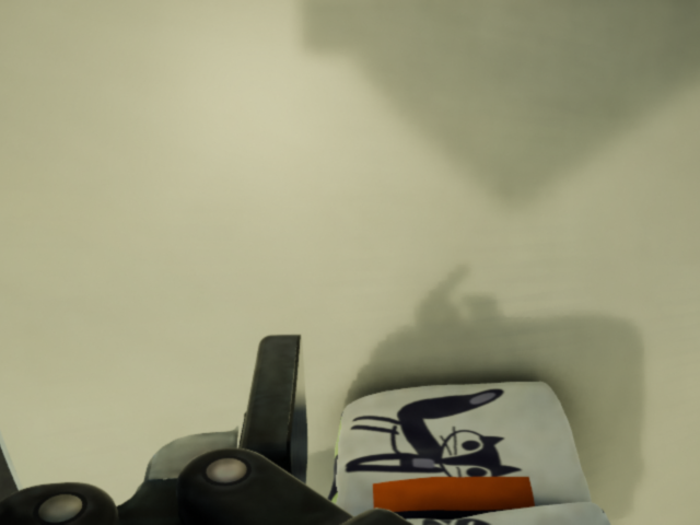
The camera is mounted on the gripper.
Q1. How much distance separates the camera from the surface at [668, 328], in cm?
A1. About 33.7 cm

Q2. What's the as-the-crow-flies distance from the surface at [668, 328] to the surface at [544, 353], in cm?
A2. About 4.5 cm

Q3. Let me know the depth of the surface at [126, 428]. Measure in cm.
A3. About 35.3 cm

